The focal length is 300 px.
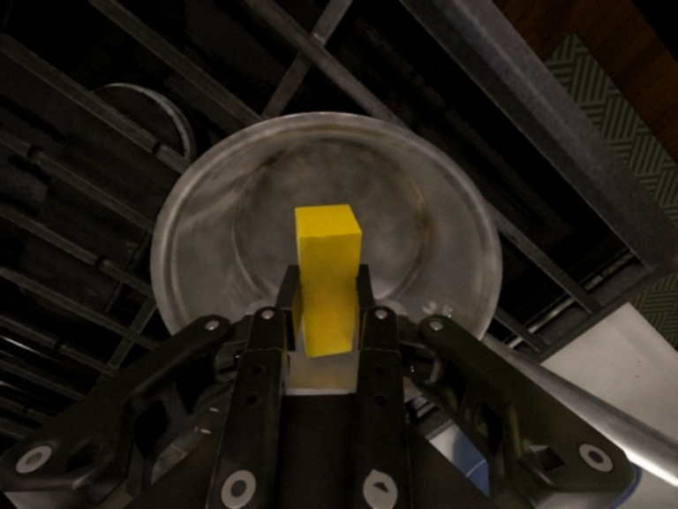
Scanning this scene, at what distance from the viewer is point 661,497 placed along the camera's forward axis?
413mm

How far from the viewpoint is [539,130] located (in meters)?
0.181

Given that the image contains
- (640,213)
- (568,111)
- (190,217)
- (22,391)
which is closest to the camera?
(190,217)

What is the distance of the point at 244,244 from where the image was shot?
20.4 cm

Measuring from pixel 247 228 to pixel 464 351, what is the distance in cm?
15.5

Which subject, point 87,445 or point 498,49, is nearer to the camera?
point 87,445

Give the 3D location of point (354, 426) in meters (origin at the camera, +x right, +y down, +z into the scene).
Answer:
(0.003, 0.038, 0.066)

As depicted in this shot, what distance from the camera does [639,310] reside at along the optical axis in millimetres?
1371

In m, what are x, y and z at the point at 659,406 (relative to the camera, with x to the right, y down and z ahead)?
(0.361, 0.171, 0.334)

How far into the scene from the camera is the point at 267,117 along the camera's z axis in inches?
7.04

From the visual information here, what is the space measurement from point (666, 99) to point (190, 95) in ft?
4.953

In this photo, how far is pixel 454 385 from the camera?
4.15 inches

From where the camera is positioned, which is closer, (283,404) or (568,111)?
(283,404)

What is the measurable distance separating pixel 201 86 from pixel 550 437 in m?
0.214

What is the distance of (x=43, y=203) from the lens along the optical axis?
9.25 inches

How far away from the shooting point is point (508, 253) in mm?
269

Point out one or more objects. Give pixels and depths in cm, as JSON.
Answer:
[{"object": "stovetop", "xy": [24, 57], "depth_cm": 16.5}]

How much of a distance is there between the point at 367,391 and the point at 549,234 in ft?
0.832
